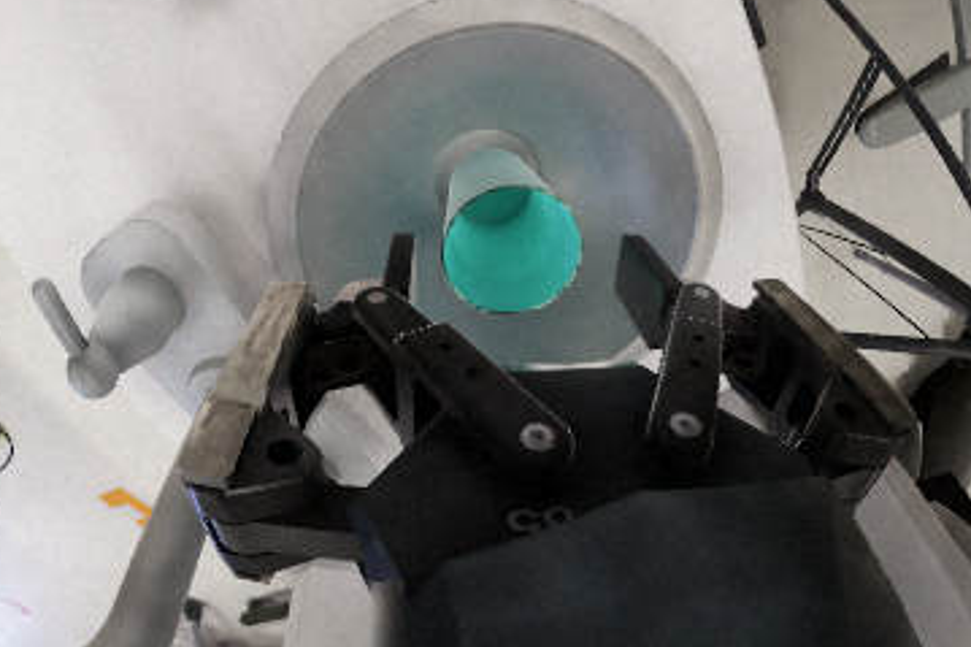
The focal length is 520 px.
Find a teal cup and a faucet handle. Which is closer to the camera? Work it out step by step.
Teal cup: at (482, 244), depth ≈ 22.3 cm
Faucet handle: at (147, 296), depth ≈ 15.3 cm
Comparison: 15.3 < 22.3
Closer to the camera: faucet handle
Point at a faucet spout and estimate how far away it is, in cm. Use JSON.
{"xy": [166, 556], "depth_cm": 11.4}
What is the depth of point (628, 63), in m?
0.147
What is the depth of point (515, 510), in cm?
7.0
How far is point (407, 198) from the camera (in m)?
0.230
